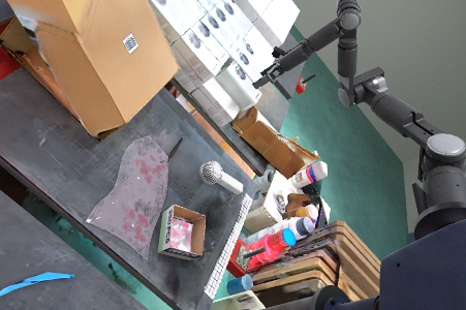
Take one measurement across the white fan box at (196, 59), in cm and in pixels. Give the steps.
Real size ≈ 14.1 cm
Edge pixels: (178, 39), (212, 77)
Apparent size = √((212 − 178)² + (77 − 39)²) = 51 px
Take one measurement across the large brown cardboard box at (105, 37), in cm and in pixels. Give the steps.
Real size ≈ 30.4 cm
Edge pixels: (34, 79), (152, 11)
Apparent size = √((152 − 34)² + (79 − 11)²) = 136 px
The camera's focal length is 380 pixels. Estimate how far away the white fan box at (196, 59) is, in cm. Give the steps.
Depth = focal length × real size / apparent size = 380 × 14.1 / 51 = 105.1 cm
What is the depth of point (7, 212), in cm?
66.0
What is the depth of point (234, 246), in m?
1.015
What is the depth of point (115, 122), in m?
0.797
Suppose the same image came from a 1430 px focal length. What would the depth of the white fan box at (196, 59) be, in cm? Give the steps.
Depth = focal length × real size / apparent size = 1430 × 14.1 / 51 = 395.4 cm
